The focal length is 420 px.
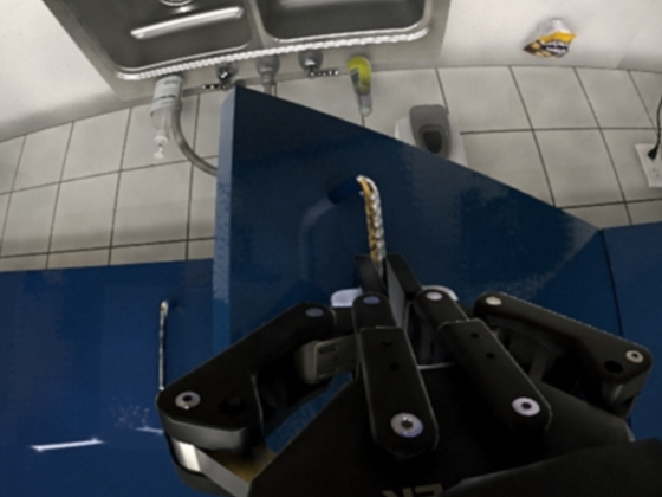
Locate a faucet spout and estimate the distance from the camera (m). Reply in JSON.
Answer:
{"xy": [182, 141], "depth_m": 0.715}

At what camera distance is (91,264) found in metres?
0.88

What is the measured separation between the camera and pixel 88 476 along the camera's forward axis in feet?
1.29

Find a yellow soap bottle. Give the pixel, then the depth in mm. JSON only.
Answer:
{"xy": [356, 71], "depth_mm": 899}

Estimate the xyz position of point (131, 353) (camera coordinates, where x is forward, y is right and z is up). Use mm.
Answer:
(436, -227, -123)

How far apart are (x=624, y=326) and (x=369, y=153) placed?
39.2 cm

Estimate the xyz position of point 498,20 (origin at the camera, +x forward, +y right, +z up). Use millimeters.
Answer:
(807, 389, 509)

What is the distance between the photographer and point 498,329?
121mm

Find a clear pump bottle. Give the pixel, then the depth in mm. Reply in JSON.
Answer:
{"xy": [169, 91], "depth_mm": 889}

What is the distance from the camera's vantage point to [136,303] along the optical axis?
45.4 centimetres

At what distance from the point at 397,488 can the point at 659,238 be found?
1.796 ft

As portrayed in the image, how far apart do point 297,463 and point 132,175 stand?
3.326ft

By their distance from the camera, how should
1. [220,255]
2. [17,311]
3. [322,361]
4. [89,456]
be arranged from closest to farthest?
[322,361]
[220,255]
[89,456]
[17,311]

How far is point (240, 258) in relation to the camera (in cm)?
16.2

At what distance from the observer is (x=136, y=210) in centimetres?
91.0

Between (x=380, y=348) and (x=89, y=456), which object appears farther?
(x=89, y=456)

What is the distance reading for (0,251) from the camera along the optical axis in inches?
35.93

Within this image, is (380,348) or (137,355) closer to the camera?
(380,348)

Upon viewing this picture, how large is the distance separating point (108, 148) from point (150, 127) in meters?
0.13

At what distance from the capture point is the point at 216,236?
0.575ft
